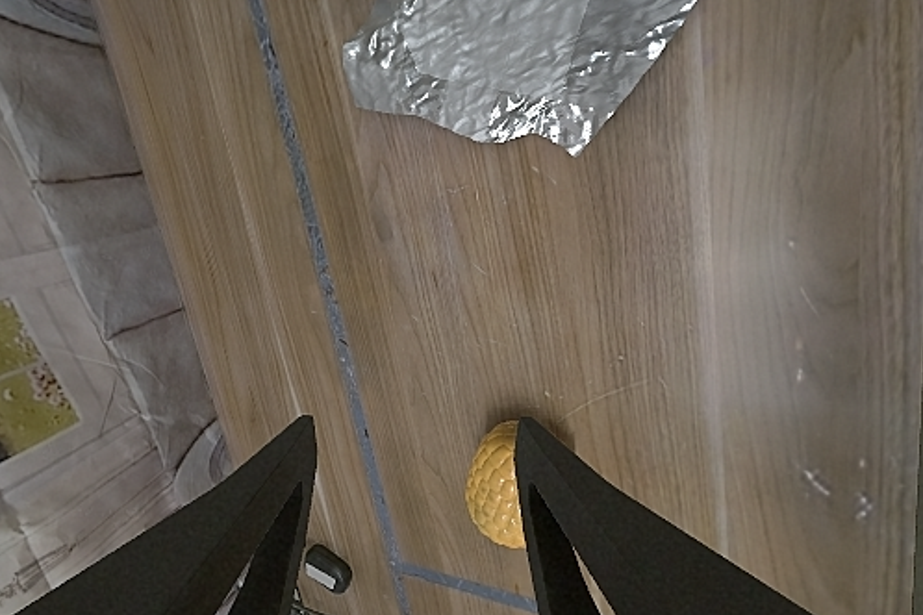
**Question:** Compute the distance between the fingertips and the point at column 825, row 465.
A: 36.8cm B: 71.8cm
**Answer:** A

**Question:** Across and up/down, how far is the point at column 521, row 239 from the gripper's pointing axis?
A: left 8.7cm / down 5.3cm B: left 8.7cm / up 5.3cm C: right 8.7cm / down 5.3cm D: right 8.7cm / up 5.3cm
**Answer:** C

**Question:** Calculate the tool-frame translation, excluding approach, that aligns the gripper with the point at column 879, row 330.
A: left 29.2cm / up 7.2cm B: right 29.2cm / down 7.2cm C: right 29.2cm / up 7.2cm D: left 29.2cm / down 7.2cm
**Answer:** B

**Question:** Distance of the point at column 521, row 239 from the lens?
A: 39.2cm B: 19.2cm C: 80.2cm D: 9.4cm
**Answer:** A

